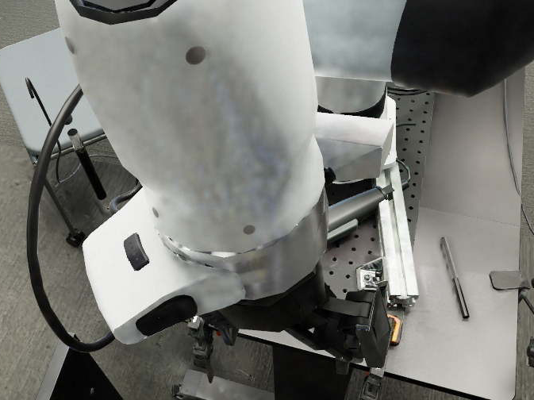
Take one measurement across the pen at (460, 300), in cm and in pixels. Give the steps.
Physical size ≈ 6.5 cm
Opposite edges: (454, 277), (466, 318)
Size in the image = √((466 − 454)² + (318 − 277)²) = 43 px
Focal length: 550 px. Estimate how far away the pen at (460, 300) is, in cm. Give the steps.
Distance = focal length × physical size ÷ size in the image = 550 × 6.5 ÷ 43 = 83.1 cm
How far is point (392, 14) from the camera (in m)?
0.214
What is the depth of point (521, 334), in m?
1.569
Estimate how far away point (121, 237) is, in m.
0.283
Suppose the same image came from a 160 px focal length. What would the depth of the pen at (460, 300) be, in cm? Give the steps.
Distance = focal length × physical size ÷ size in the image = 160 × 6.5 ÷ 43 = 24.2 cm
